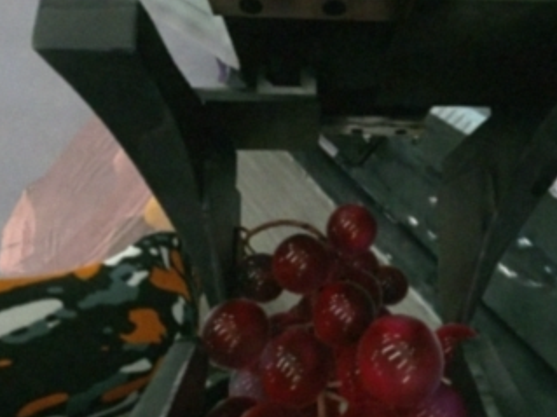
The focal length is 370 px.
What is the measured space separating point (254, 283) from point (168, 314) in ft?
0.536

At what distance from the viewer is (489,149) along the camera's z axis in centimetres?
11.2

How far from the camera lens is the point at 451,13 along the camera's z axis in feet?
0.239

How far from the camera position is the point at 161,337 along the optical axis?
10.55 inches

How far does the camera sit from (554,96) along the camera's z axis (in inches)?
3.09

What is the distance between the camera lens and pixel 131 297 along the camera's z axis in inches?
10.68

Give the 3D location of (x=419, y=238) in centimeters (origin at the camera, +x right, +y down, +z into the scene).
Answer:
(14.1, 2.7, 33.6)

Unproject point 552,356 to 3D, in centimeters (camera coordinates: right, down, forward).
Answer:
(20.4, 10.8, 24.7)

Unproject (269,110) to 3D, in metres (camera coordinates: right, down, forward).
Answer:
(-0.001, -0.036, 0.132)

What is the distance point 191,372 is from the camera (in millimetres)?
98

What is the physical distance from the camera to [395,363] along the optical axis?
0.080 metres

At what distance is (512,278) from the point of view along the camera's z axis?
275 millimetres

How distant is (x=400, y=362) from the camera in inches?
3.13
